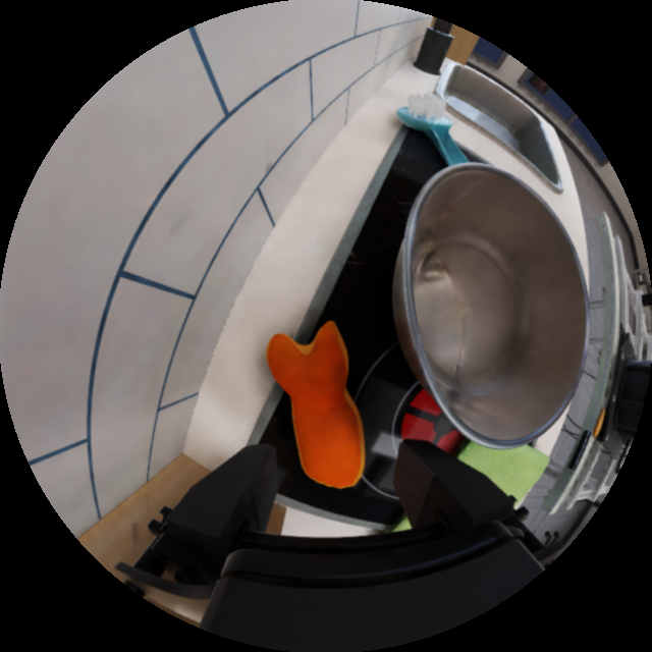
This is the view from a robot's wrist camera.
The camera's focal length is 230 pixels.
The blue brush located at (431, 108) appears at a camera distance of 8.6 centimeters.
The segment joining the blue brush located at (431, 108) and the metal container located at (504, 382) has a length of 17.6 centimeters.
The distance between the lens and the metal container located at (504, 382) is 9.6 centimeters.
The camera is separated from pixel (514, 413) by 7.5 centimeters.
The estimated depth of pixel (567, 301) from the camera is 7.3 centimeters.
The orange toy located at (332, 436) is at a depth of 8.0 centimeters.
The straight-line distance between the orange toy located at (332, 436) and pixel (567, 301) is 14.3 centimeters.
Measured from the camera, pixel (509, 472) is 9.1 centimeters away.
